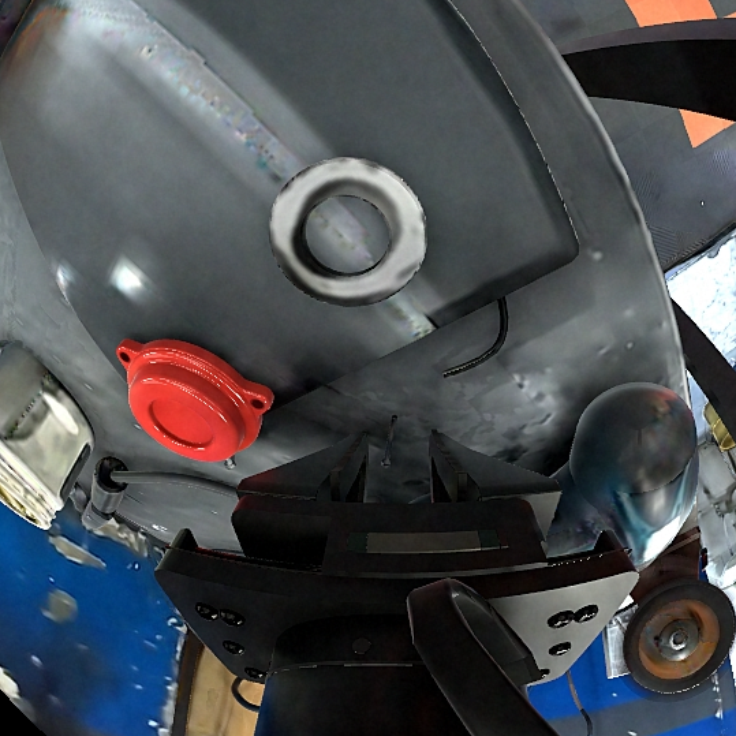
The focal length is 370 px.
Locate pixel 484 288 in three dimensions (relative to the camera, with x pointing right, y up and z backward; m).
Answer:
(0.034, 0.023, -0.101)

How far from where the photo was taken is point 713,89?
0.10 meters

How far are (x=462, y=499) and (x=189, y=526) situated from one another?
0.30m

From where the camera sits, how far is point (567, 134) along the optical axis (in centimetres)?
7.6

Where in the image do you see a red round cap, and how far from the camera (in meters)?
(185,392), 0.116 meters

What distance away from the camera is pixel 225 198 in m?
0.09

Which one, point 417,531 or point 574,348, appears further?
point 574,348

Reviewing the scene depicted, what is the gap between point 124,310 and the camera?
11.8cm

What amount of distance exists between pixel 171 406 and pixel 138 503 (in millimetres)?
230

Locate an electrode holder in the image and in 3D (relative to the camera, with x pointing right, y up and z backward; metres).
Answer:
[103,508], at (-0.219, -0.119, -0.233)

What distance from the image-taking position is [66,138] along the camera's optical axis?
0.242 feet

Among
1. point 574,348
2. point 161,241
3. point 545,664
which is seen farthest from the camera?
point 574,348

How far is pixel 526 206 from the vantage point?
8.3 cm

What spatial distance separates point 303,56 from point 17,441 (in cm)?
22.1

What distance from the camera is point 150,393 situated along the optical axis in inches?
4.69

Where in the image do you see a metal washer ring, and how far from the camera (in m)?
(295, 204), 0.086 m

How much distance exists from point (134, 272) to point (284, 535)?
0.10 metres

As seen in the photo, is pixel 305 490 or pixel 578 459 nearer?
pixel 305 490

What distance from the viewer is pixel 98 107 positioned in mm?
68

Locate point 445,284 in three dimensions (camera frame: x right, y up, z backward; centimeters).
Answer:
(2.2, 2.4, -10.2)

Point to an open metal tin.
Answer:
(18, 430)
